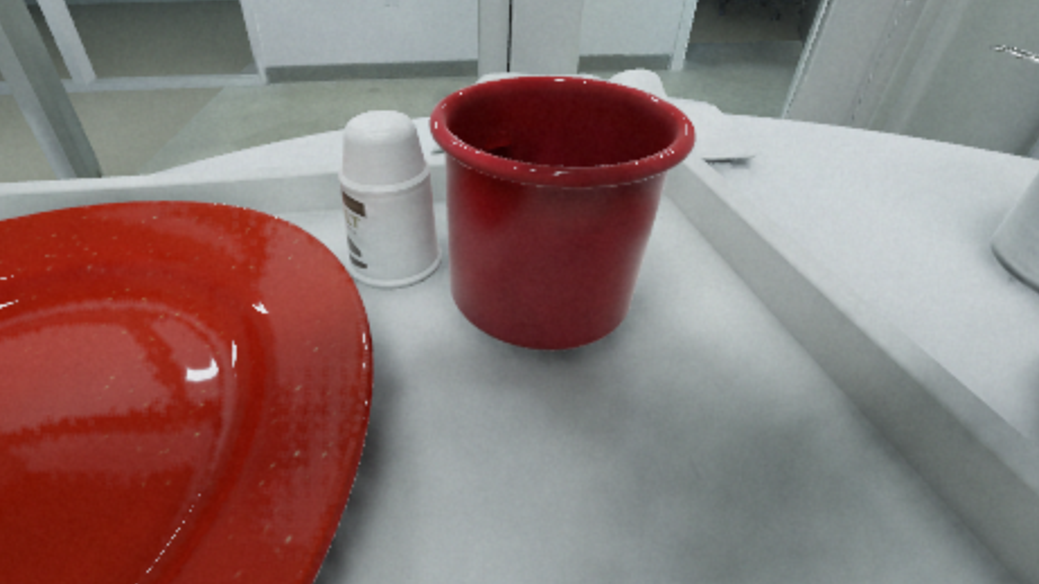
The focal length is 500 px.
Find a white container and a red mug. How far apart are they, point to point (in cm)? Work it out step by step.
White container: at (393, 219), depth ≈ 20.6 cm
Red mug: at (512, 163), depth ≈ 14.4 cm
Difference across the image ≈ 4.5 cm
Depth difference = 20.6 - 14.4 = 6.2 cm
Total distance = √(difference across the image² + depth difference²) = √(4.5² + 6.2²) = 7.7 cm
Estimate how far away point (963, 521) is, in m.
0.138
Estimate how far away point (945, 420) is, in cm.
14.3
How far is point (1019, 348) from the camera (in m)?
0.199
